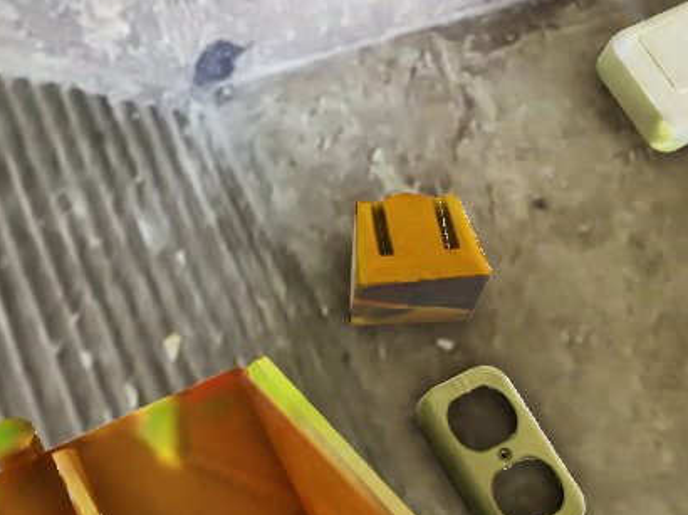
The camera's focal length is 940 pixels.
width across the small orange box at [413, 269]: 5.8 centimetres.
the small orange box at [413, 269] camera depth: 41.3 centimetres.
camera depth of the cream double socket cover plate at [462, 462]: 42.4 centimetres.
